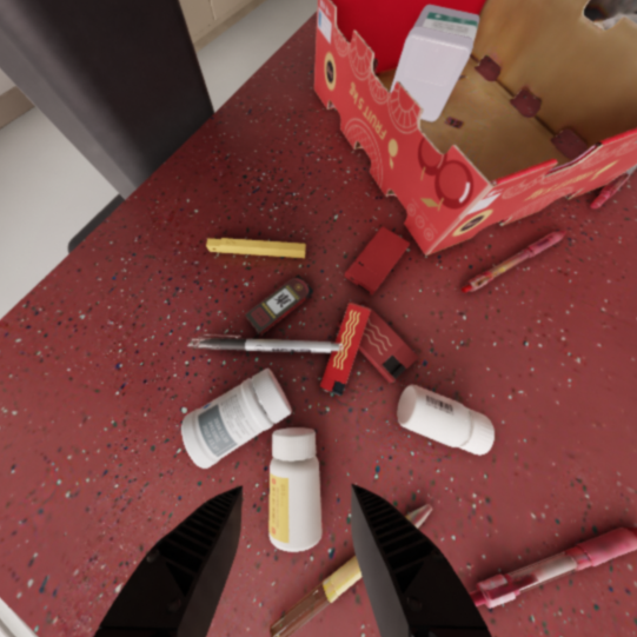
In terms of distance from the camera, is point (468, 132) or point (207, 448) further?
point (468, 132)

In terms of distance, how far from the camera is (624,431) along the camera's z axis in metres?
0.228

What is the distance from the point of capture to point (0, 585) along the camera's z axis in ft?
0.520

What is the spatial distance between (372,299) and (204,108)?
14.47 inches

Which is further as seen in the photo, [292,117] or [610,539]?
[292,117]

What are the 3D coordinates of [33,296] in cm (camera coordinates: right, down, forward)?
(-28.7, -2.5, 21.0)

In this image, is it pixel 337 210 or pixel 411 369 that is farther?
pixel 337 210

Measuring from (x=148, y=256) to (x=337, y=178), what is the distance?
0.233 metres

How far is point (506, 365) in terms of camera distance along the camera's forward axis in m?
0.235

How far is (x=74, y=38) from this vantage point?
16.9cm

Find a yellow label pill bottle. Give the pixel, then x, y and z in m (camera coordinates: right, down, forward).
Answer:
[294,480], at (-0.018, 0.105, 0.163)

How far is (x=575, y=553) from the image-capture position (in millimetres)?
195

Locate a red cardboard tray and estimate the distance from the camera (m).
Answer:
(626, 113), 0.261 m

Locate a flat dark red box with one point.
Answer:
(376, 334)

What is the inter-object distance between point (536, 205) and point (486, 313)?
126mm

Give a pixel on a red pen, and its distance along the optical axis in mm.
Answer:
[584, 551], 195 mm

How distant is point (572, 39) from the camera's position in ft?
0.874

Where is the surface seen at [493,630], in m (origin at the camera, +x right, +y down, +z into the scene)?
(0.115, 0.207, 0.185)

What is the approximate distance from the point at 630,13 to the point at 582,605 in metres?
1.042

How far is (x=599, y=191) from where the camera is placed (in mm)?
299

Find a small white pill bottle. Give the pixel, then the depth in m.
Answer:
(442, 412), 0.186 m

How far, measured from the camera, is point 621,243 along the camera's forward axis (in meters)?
0.281
